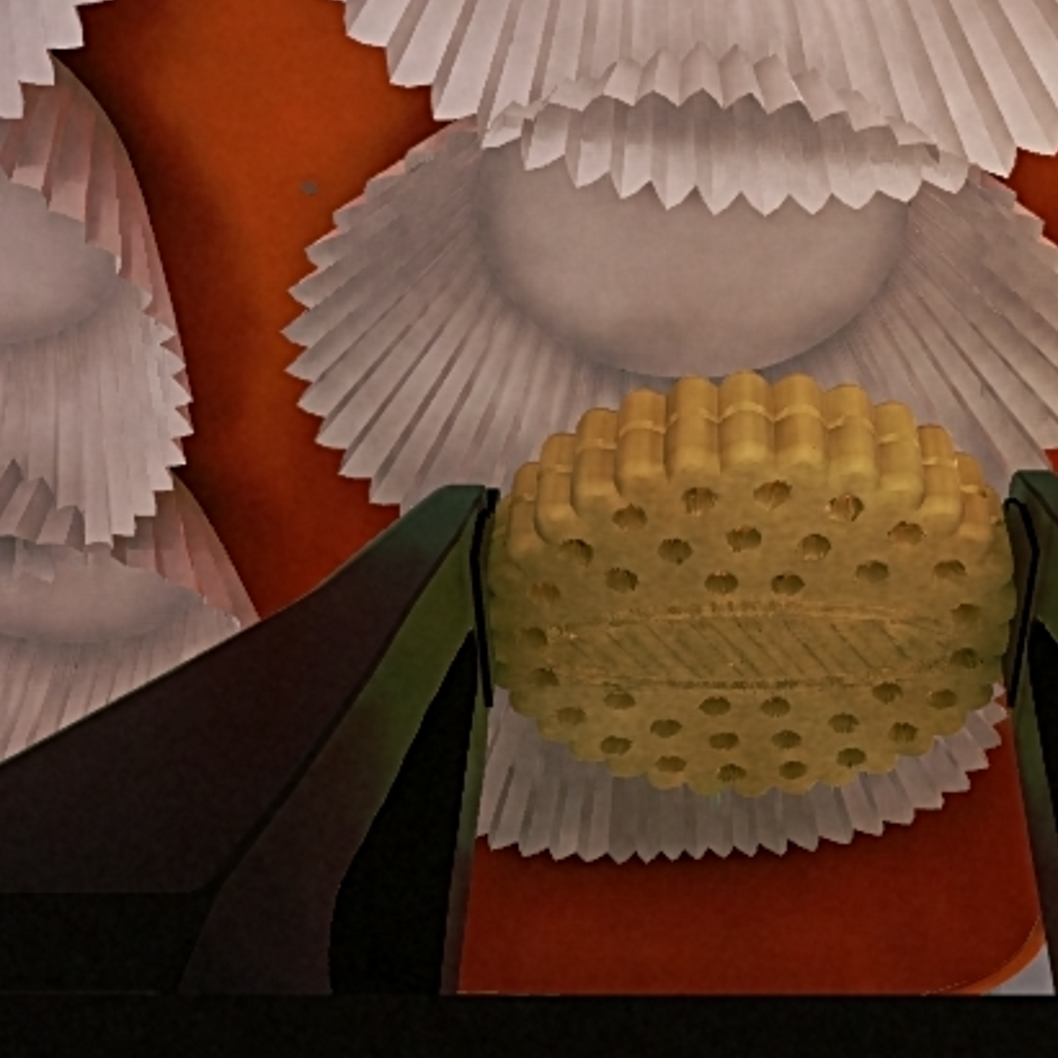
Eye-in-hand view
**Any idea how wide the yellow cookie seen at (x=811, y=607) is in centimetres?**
About 4.5 centimetres.

